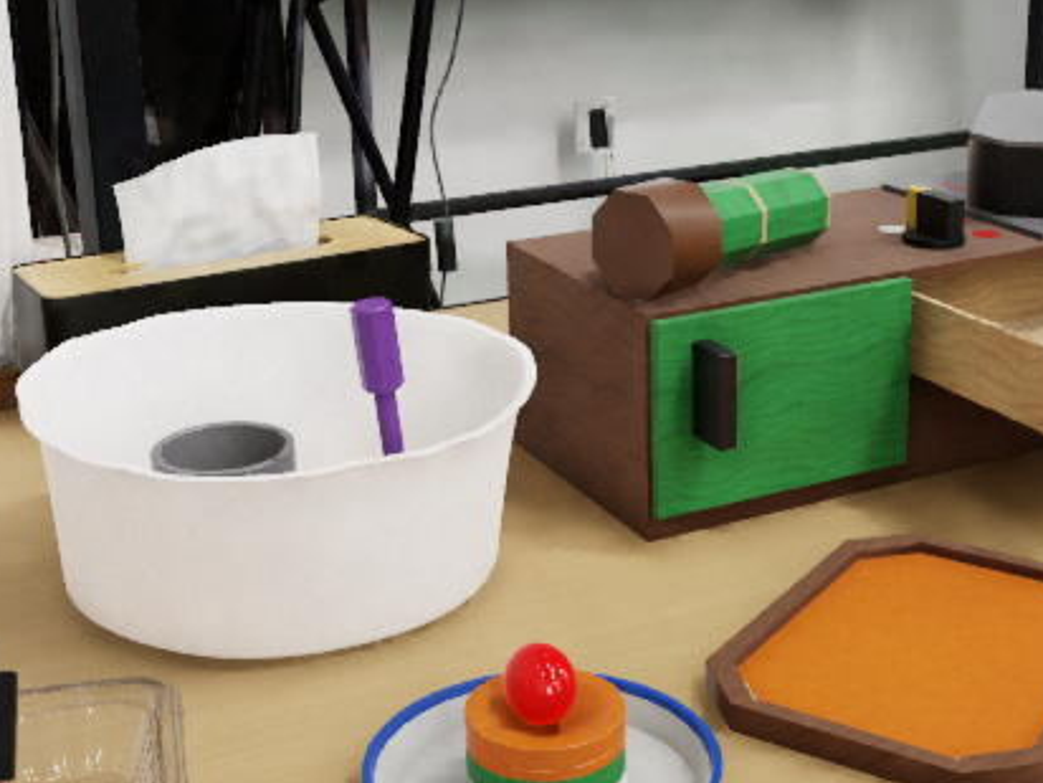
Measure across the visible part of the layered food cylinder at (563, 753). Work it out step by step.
Physical size ≈ 5.4 cm
Endpoints: (466, 758), (624, 751)
Size in pixels = √((624 − 466)² + (758 − 751)²) = 158 px
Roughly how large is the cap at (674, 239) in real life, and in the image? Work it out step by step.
Physical size ≈ 6.0 cm
Endpoints: (592, 239), (721, 239)
Size in pixels = 721 − 592 = 129 px
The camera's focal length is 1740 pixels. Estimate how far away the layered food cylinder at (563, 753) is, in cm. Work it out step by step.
Depth = focal length × physical size / size in pixels = 1740 × 5.4 / 158 = 59.5 cm
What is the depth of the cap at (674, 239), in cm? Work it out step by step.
Depth = focal length × physical size / size in pixels = 1740 × 6.0 / 129 = 80.9 cm
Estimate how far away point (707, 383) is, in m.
0.787
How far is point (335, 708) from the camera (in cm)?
68.0
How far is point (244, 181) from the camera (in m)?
1.050
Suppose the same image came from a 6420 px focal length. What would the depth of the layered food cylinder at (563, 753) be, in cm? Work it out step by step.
Depth = focal length × physical size / size in pixels = 6420 × 5.4 / 158 = 219.4 cm
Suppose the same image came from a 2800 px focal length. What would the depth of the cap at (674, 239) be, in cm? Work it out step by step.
Depth = focal length × physical size / size in pixels = 2800 × 6.0 / 129 = 130.2 cm
